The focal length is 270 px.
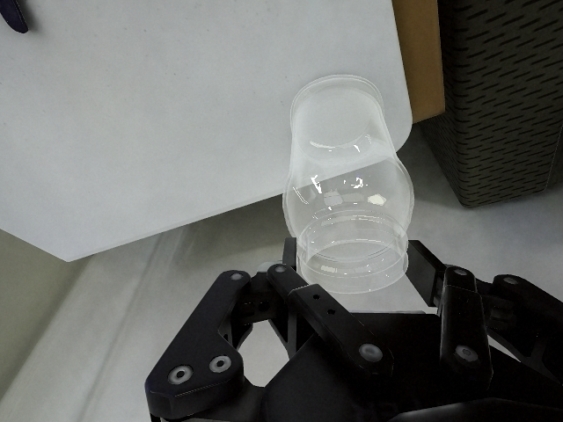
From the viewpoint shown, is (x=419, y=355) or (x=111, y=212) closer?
(x=419, y=355)

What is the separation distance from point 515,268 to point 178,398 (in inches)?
17.33

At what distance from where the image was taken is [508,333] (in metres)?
0.11

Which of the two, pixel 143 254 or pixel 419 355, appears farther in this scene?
pixel 143 254

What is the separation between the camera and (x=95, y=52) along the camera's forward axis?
0.797 feet

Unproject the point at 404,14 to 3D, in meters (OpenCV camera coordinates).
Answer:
(0.109, -0.173, 0.232)

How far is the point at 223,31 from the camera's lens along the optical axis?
0.22 m

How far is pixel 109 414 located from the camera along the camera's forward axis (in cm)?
51.5

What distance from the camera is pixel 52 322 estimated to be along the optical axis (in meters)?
0.81

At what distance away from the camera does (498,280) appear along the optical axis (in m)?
0.11

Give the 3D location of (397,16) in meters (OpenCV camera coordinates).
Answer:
(0.103, -0.172, 0.233)

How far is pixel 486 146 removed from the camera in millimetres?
330

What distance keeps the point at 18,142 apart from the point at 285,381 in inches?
15.82

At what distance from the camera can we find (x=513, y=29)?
9.38 inches

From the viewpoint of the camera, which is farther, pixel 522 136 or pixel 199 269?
pixel 199 269

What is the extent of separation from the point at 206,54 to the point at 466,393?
0.881 feet

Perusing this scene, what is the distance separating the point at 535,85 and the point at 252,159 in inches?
12.41
